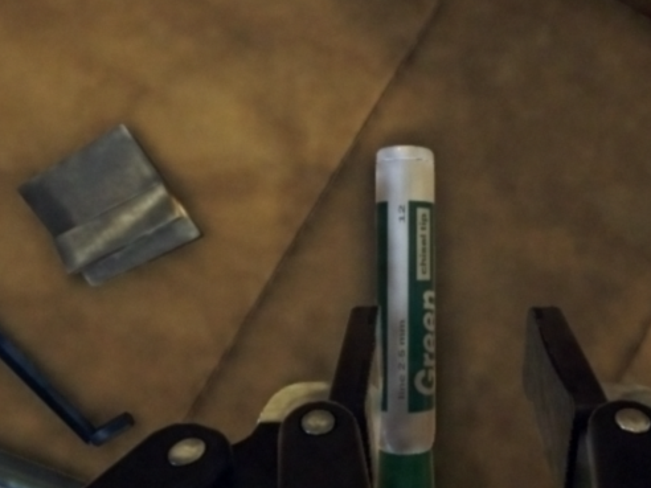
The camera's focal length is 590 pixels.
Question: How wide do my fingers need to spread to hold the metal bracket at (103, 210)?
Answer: 0.037 m

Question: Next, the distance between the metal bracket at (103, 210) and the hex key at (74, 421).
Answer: 0.064 m

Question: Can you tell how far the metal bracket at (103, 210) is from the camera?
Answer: 0.182 m

